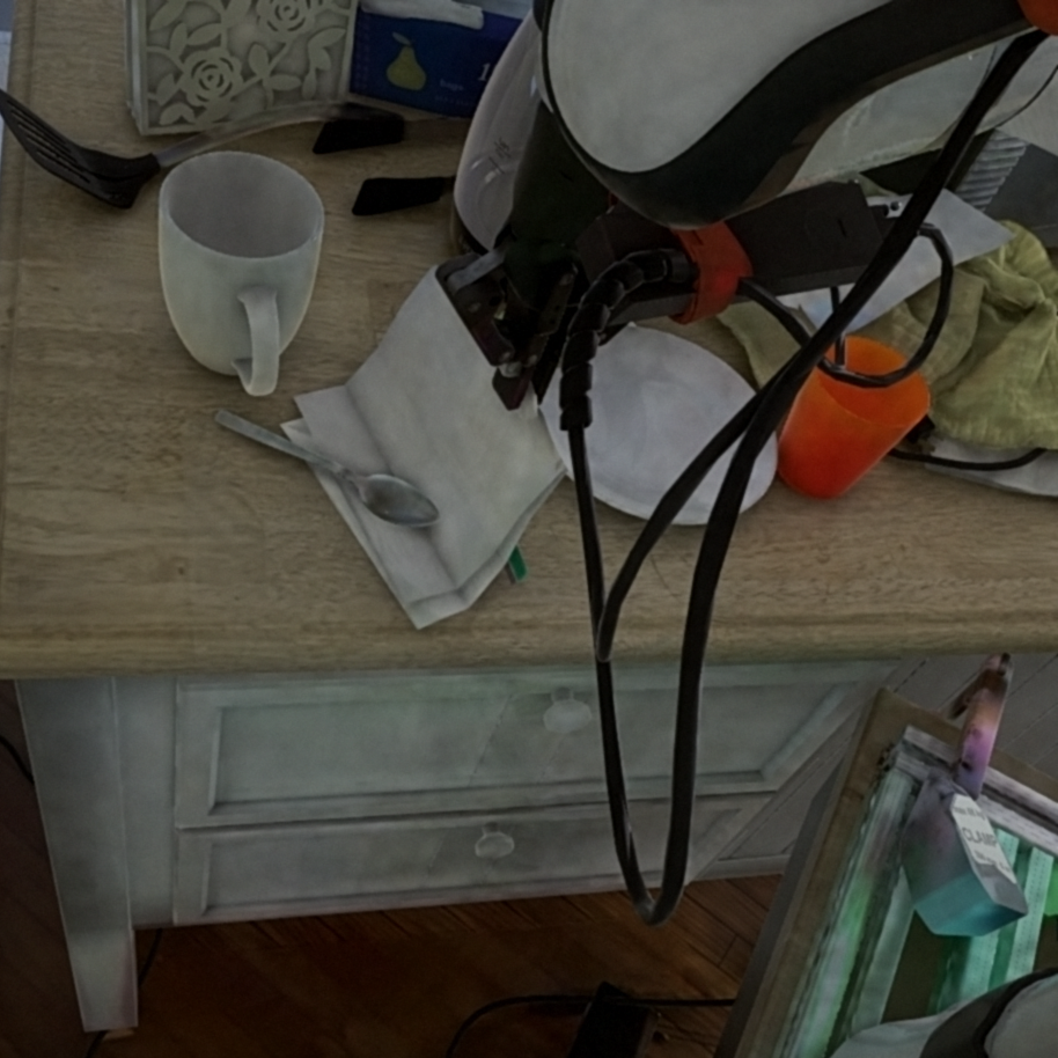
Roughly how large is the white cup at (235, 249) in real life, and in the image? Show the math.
Real size ≈ 13.0 cm
Opposite edges: (218, 371), (249, 152)
Size in pixels = √((249 − 218)² + (371 − 152)²) = 221 px
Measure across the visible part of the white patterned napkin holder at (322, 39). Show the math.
Real size ≈ 16.0 cm
Opposite edges: (125, 67), (348, 67)
Size in pixels = 348 − 125 = 223 px
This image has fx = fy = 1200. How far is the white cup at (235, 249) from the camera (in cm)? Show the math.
Depth = focal length × real size ÷ size in pixels = 1200 × 13.0 ÷ 221 = 70.6 cm
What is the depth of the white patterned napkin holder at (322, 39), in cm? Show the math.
Depth = focal length × real size ÷ size in pixels = 1200 × 16.0 ÷ 223 = 86.1 cm
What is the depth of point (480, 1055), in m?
1.454
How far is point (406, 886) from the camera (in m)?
1.065
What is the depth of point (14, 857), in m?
1.467
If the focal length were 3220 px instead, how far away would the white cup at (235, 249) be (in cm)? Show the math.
Depth = focal length × real size ÷ size in pixels = 3220 × 13.0 ÷ 221 = 189.4 cm
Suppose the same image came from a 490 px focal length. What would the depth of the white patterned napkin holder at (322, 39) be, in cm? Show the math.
Depth = focal length × real size ÷ size in pixels = 490 × 16.0 ÷ 223 = 35.2 cm
